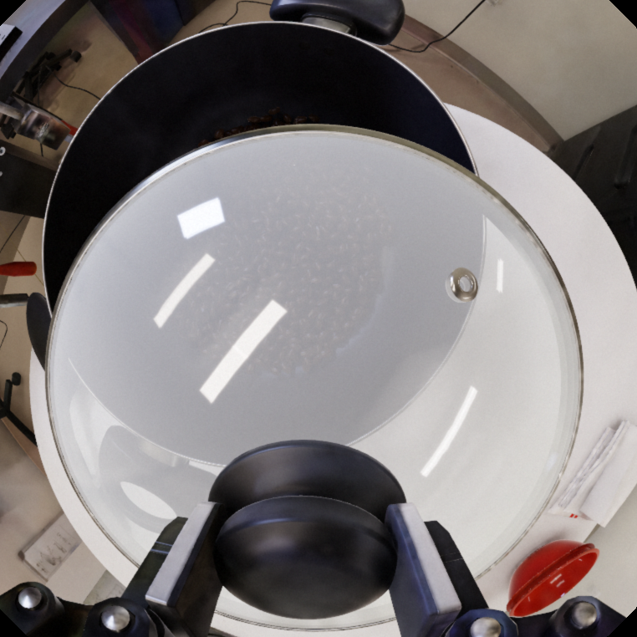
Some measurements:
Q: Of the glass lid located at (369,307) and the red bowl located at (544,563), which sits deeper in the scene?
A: the red bowl
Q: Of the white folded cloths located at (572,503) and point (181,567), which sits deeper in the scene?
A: the white folded cloths located at (572,503)
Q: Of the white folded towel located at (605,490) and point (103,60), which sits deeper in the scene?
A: point (103,60)
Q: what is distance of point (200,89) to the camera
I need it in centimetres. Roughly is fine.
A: 16 centimetres
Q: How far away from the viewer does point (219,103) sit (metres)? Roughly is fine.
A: 0.18 metres
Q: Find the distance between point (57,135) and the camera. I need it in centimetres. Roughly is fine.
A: 14 centimetres
